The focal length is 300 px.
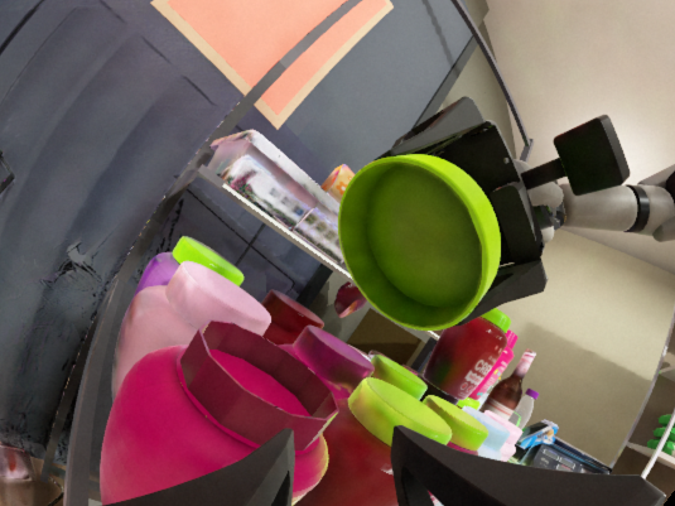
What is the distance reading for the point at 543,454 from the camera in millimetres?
628

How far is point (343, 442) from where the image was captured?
0.559 feet

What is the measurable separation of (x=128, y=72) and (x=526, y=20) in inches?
65.40

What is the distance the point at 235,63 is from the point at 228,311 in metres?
0.507

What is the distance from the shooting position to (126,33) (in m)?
0.317

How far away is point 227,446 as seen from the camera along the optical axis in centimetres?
9.2

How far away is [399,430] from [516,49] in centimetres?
183.4

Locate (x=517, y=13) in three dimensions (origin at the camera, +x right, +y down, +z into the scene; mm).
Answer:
(915, -1153, 941)

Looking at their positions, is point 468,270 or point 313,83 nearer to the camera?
point 468,270

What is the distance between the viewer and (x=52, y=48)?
23.8 cm

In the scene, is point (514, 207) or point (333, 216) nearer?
point (514, 207)

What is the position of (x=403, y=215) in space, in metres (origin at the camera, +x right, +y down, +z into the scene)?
(0.036, -0.020, 0.159)

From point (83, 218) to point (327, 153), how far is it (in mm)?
559

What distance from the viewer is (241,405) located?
0.325 ft

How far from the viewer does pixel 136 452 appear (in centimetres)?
8.0

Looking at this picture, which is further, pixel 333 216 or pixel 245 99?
pixel 245 99

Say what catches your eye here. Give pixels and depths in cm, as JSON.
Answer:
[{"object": "red jar", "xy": [449, 357], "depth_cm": 40.5}]

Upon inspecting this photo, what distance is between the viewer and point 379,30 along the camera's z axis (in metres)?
0.655
